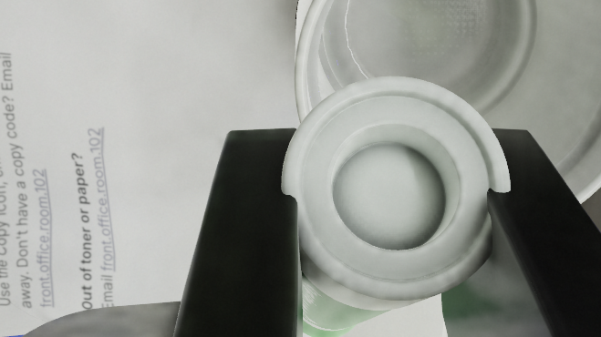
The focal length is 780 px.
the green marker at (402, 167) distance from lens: 68 mm
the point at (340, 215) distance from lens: 67 mm
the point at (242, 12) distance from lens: 295 mm
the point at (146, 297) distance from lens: 337 mm
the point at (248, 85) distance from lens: 304 mm
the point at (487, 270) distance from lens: 63 mm
